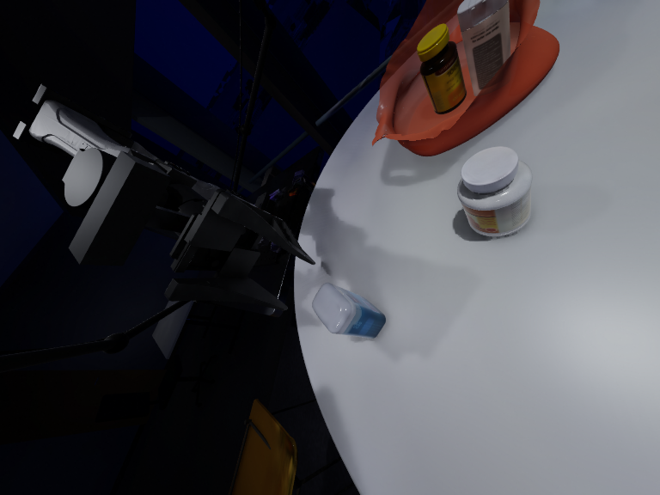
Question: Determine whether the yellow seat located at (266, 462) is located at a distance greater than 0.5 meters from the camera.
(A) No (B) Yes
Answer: (B) Yes

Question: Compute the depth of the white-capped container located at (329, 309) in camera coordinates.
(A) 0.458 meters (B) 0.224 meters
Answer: (B) 0.224 meters

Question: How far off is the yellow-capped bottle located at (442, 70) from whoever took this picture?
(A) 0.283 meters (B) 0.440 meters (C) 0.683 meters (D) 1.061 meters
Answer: (A) 0.283 meters

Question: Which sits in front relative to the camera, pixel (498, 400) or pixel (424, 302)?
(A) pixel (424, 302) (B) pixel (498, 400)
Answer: (B) pixel (498, 400)

